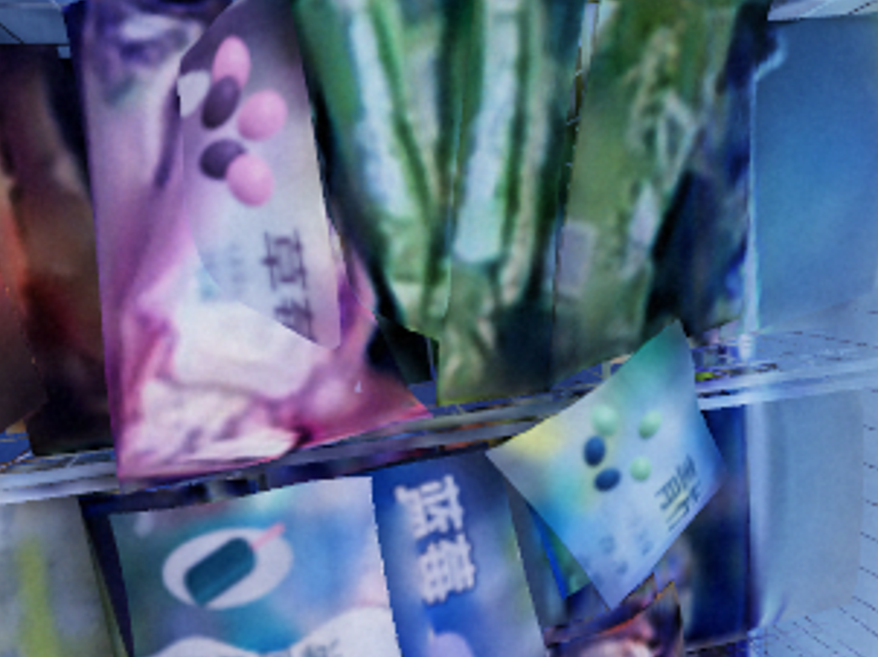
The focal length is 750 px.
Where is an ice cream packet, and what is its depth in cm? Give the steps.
Pixel: (283, 574)
Endpoints: (130, 629), (386, 587)
Span in the image = √((386 − 130)² + (629 − 587)²) = 259 px
Real span ≈ 9.9 cm
Depth = focal length × real span / span in the image = 750 × 9.9 / 259 = 28.7 cm
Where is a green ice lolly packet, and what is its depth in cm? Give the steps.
Pixel: (518, 178)
Endpoints: (456, 171), (558, 181)
Span in the image = √((558 − 456)² + (181 − 171)²) = 102 px
Real span ≈ 4.5 cm
Depth = focal length × real span / span in the image = 750 × 4.5 / 102 = 33.1 cm
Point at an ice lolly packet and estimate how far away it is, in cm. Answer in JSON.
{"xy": [635, 489], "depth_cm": 31.2}
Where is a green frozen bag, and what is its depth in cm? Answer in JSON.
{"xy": [684, 111], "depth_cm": 32.0}
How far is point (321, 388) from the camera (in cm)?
29.8
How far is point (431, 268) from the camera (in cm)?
31.0
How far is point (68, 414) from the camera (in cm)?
31.0
